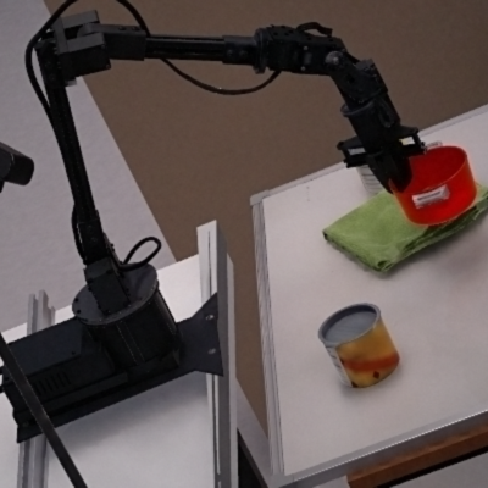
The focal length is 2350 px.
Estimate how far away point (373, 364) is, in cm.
235.6
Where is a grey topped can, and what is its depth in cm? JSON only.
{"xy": [375, 354], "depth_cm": 235.3}
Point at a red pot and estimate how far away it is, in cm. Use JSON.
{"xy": [434, 200], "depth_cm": 243.2}
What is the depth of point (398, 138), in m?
2.46
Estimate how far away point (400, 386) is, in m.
2.34
